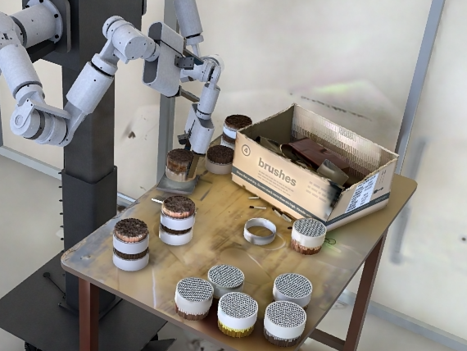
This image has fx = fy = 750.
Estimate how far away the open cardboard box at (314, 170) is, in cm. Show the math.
True size ≈ 52.1 cm
Opposite edges: (235, 131), (385, 206)
Apparent size = sqrt((385 - 235)^2 + (206 - 131)^2) = 168 px
Depth = focal length * true size / apparent size = 750 * 52.1 / 168 = 232.6 cm
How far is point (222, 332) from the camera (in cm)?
185.8
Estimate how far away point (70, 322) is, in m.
2.712
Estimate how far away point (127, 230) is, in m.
2.009
